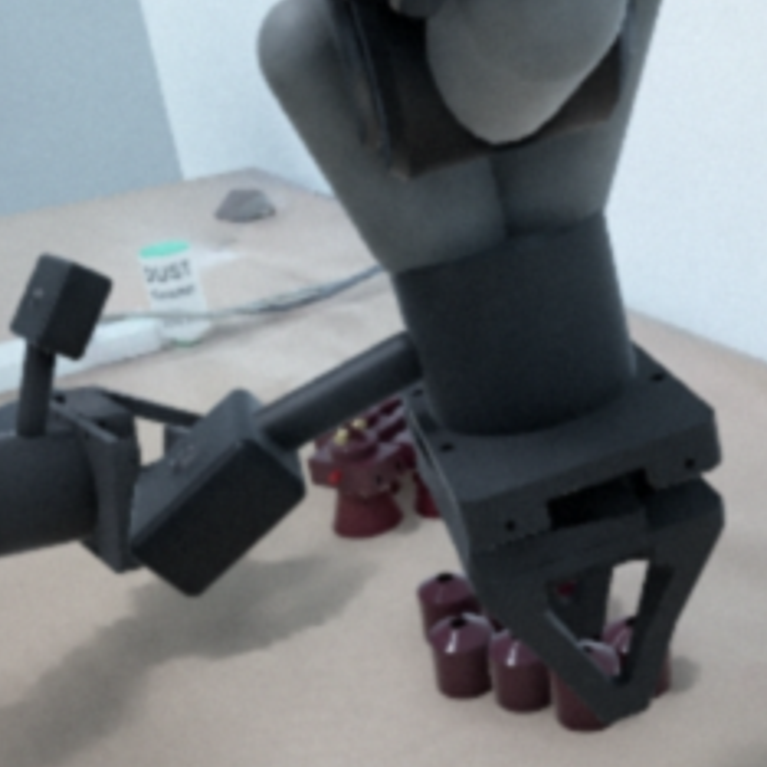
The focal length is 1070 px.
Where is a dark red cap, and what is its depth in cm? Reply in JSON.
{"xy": [463, 667], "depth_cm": 47.6}
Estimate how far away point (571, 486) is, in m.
0.25
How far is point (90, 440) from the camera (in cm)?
50.2
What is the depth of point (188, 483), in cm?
25.8
